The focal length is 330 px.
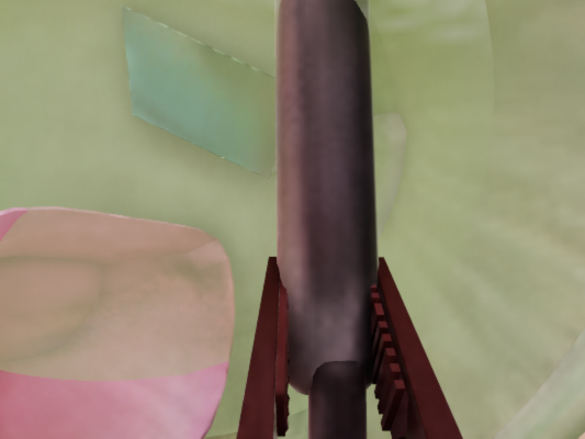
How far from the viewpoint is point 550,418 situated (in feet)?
0.347

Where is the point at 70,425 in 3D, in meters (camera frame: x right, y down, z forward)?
(-0.093, 0.087, 0.139)

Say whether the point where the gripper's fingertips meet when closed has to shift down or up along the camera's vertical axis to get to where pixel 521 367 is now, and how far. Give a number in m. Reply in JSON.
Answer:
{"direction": "down", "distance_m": 0.028}

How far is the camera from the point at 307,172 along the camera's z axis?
0.098m

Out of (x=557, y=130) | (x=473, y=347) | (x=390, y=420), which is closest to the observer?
(x=390, y=420)

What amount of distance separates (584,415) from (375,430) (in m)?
0.074

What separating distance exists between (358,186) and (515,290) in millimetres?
71

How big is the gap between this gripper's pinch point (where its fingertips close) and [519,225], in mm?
72

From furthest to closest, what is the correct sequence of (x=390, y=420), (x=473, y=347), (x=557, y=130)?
(x=473, y=347) → (x=557, y=130) → (x=390, y=420)

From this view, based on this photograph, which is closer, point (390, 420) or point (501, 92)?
point (390, 420)

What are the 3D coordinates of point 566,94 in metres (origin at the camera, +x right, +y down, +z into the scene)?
(0.081, -0.037, 0.097)

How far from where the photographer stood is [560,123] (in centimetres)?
10.1

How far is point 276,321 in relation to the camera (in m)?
0.085

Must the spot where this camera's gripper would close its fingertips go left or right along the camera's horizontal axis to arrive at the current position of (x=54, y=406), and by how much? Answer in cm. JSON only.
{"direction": "left", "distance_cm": 11.7}

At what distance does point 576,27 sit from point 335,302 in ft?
0.328

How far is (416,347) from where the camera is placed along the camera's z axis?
79 millimetres

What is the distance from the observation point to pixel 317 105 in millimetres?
102

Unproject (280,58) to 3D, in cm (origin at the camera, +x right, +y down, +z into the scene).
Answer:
(-0.4, -5.3, 10.8)

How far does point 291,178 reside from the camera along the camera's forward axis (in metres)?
0.099

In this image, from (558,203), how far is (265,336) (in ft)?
0.327

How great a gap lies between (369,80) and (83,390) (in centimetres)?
18.6

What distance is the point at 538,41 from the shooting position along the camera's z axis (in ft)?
0.329

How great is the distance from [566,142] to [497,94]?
1.18 inches

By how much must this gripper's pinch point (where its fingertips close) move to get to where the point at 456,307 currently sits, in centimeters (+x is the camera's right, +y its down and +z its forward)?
(5.7, 1.5, 2.6)

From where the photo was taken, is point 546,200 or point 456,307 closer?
point 546,200

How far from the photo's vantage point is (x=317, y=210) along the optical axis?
9.7cm
